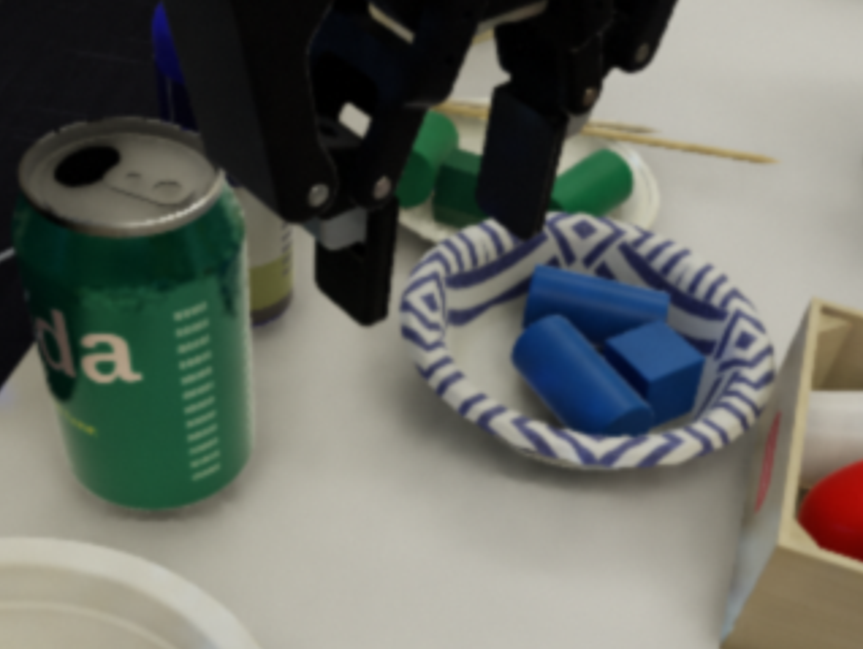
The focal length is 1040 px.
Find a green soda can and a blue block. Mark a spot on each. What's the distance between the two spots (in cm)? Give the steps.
Green soda can: at (183, 433), depth ≈ 32.8 cm
Blue block: at (647, 367), depth ≈ 39.8 cm
Difference in the image plane ≈ 16.1 cm
Depth difference = 39.8 - 32.8 = 7.0 cm
Distance = √(difference in the image plane² + depth difference²) = √(16.1² + 7.0²) = 17.6 cm
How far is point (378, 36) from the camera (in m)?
0.21
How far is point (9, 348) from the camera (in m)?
1.44
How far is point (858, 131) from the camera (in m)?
0.62
